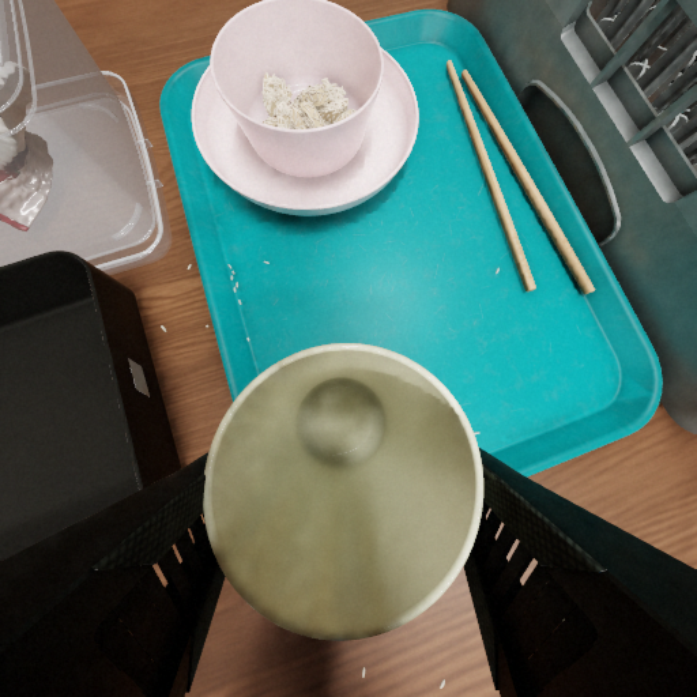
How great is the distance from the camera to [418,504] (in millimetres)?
84

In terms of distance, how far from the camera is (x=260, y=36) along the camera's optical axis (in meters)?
0.18

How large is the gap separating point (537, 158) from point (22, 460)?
0.47 m

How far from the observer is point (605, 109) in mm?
166

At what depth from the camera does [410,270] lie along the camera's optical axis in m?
0.20

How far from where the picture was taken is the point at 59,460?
6.54 inches

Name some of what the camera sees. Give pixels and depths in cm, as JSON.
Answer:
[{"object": "wooden chopstick", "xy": [482, 106], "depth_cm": 21.8}, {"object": "pale green cup", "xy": [387, 477], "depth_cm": 11.0}]

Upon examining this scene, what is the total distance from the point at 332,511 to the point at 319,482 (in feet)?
0.06

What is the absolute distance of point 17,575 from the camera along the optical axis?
33 millimetres

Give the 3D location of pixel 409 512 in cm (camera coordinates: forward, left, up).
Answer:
(8.5, -2.2, -6.0)

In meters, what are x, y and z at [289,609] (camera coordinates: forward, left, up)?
(0.060, 0.015, -0.068)

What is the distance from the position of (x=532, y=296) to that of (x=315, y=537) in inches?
9.01

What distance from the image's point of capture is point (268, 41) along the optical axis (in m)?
0.18

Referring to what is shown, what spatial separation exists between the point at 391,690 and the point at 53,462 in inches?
10.97

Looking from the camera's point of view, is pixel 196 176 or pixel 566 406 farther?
pixel 196 176

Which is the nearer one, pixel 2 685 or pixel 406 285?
pixel 2 685

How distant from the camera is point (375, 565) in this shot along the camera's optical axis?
7.4 cm
